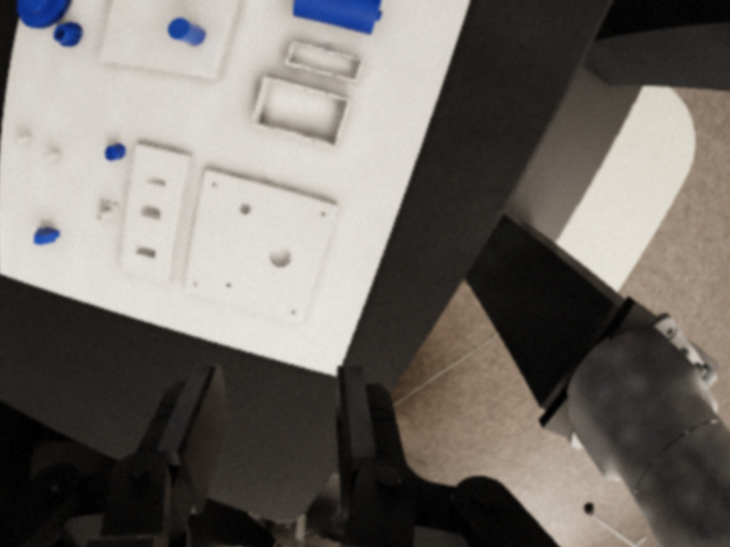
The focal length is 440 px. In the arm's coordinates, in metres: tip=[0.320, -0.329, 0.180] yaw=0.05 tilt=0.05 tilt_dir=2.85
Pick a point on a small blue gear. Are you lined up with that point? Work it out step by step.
Small blue gear: pixel (65, 33)
Where the gripper would land: (323, 207)
Error right in the image ≈ -0.211 m
Error up in the image ≈ 0.164 m
Image right, in the arm's axes = (cos(yaw), sin(yaw)) = (cos(0.05), sin(0.05)) = (0.999, 0.050)
Image up, in the arm's axes = (-sin(yaw), cos(yaw)) = (-0.050, 0.999)
Move = error right × image right + error up × image up = -0.211 × (0.999, 0.050) + 0.164 × (-0.050, 0.999) = (-0.219, 0.153) m
Target = tip + move = (0.320, -0.329) + (-0.219, 0.153) = (0.101, -0.176) m
Length of the move = √((-0.219)² + 0.153²) = 0.267 m
Lined up (within 0.02 m)? 0.267 ≥ 0.02, so no
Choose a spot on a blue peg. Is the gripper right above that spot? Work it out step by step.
Blue peg: pixel (180, 30)
Where the gripper would land: (323, 207)
Error right in the image ≈ -0.095 m
Error up in the image ≈ 0.139 m
Image right, in the arm's axes = (cos(yaw), sin(yaw)) = (cos(0.05), sin(0.05)) = (0.999, 0.050)
Image up, in the arm's axes = (-sin(yaw), cos(yaw)) = (-0.050, 0.999)
Move = error right × image right + error up × image up = -0.095 × (0.999, 0.050) + 0.139 × (-0.050, 0.999) = (-0.102, 0.134) m
Target = tip + move = (0.320, -0.329) + (-0.102, 0.134) = (0.218, -0.195) m
Length of the move = √((-0.102)² + 0.134²) = 0.168 m
Lined up (within 0.02 m)? 0.168 ≥ 0.02, so no
